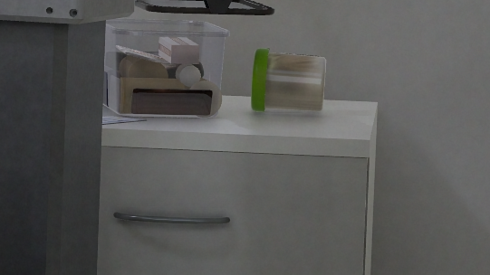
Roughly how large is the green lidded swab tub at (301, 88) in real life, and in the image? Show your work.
Real span ~ 6.4 cm
Opposite edges: (266, 80), (324, 84)
Span in the image = sqrt((324 - 266)**2 + (84 - 80)**2) = 58 px
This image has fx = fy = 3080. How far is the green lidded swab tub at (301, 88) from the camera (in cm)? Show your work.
Depth = focal length * real span / span in the image = 3080 * 6.4 / 58 = 339.9 cm
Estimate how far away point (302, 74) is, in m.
3.343
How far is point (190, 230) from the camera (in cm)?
312.6
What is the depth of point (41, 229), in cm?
276.7
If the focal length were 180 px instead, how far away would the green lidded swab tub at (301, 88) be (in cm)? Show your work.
Depth = focal length * real span / span in the image = 180 * 6.4 / 58 = 19.9 cm
